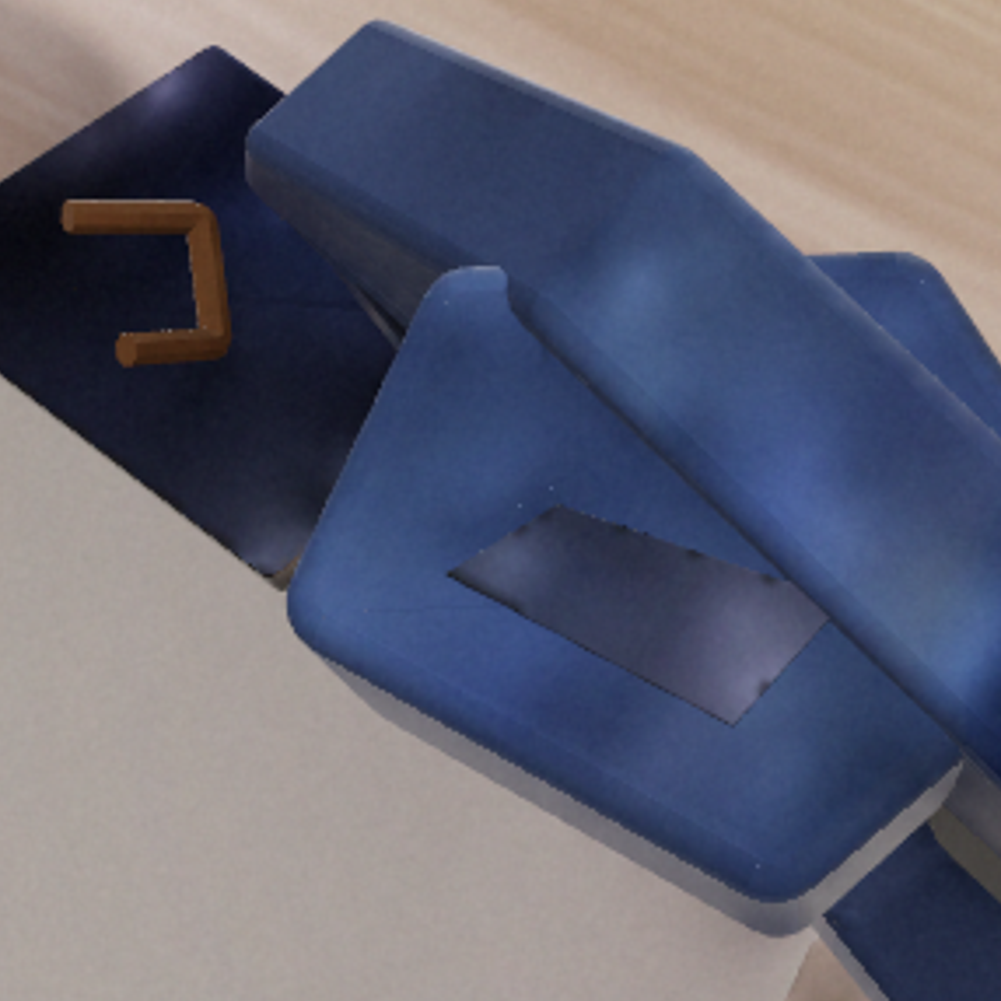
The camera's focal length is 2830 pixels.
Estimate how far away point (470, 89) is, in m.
0.222
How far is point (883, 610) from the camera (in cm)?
19.5
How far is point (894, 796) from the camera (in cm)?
19.5
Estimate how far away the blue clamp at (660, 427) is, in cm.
20.6
